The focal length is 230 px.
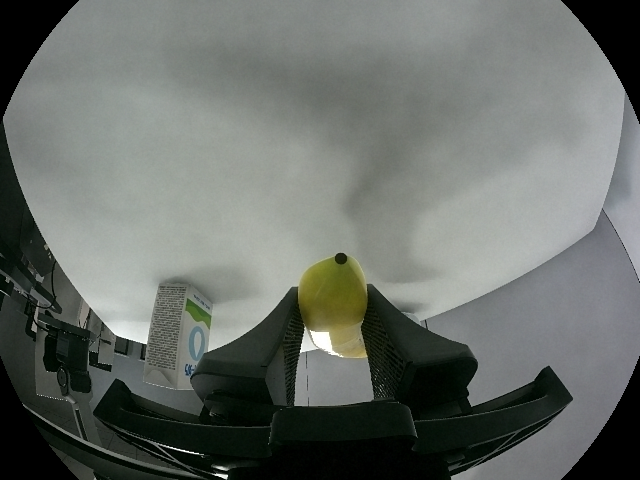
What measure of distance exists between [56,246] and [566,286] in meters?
0.67

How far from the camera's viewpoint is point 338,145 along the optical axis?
98 mm

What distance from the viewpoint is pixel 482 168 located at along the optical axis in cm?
10.9

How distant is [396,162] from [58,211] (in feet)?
0.81

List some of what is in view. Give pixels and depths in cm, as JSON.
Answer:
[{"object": "yellow banana", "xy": [345, 288], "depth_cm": 8.0}]

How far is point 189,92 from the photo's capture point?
0.07 metres

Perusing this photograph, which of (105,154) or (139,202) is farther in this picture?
(139,202)

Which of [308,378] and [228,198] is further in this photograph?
[308,378]

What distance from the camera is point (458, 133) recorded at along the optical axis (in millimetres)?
91

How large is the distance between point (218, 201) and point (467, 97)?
0.14 metres

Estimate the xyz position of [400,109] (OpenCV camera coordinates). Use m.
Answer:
(0.033, -0.054, 0.083)

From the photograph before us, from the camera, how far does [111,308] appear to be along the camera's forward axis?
298 millimetres

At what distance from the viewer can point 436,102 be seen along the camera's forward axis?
7.9 cm

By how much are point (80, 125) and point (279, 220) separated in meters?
0.13

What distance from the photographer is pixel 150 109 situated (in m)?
0.07

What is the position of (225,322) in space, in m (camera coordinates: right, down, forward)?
(-0.147, 0.128, 0.328)

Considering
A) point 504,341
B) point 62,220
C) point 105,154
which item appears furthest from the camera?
point 504,341

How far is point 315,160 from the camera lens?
0.342 feet
